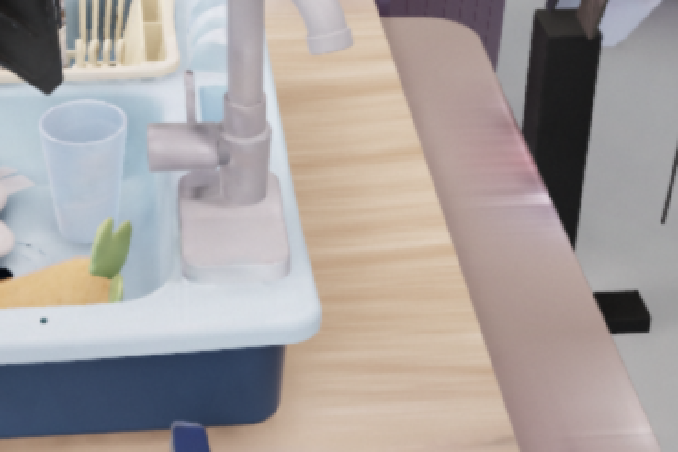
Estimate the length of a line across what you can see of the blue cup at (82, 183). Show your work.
Real size ≈ 7.9 cm
Endpoints: (82, 101), (82, 242)
Size in the image = 242 - 101 = 141 px
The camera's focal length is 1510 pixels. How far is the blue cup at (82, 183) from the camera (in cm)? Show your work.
Distance = focal length * real size / size in the image = 1510 * 7.9 / 141 = 84.6 cm
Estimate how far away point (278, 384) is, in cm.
76.2
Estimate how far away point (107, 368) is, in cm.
73.3
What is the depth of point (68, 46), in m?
1.031
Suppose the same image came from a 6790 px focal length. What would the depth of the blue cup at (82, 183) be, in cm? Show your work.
Distance = focal length * real size / size in the image = 6790 * 7.9 / 141 = 380.4 cm
